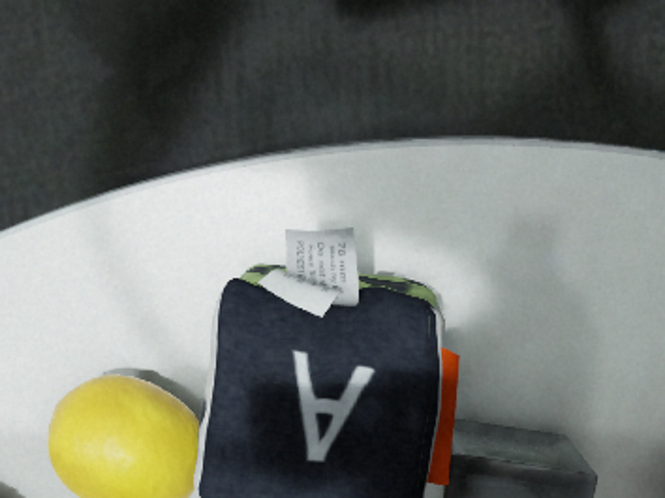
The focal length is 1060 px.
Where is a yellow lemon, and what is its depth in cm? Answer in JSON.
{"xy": [119, 442], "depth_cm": 37.9}
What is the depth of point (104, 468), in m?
0.380
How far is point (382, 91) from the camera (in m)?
1.120
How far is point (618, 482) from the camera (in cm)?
44.0
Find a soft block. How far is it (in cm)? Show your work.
Location: (329, 408)
Opposite edges: (208, 364), (456, 389)
Span in the image = √((456 − 208)² + (389 − 364)²) = 249 px
Physical span ≈ 8.2 cm
Distance from the camera = focal length × physical span ÷ span in the image = 1060 × 8.2 ÷ 249 = 34.9 cm
